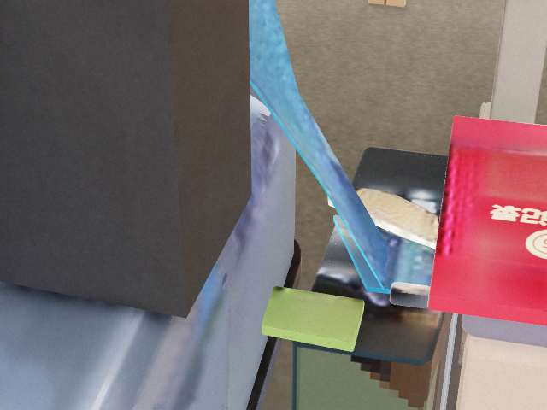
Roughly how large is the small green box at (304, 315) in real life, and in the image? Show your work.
Actual span ≈ 6.9 cm
Edge pixels: (266, 308), (359, 326)
Span in pixels = √((359 − 266)² + (326 − 308)²) = 95 px
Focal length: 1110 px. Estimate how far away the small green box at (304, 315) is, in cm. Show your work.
Depth = focal length × actual span / span in pixels = 1110 × 6.9 / 95 = 80.6 cm
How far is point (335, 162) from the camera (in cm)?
84.6
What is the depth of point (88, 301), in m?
0.726
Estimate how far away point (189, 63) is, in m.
0.627
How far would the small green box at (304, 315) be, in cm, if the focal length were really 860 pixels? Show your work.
Depth = focal length × actual span / span in pixels = 860 × 6.9 / 95 = 62.5 cm
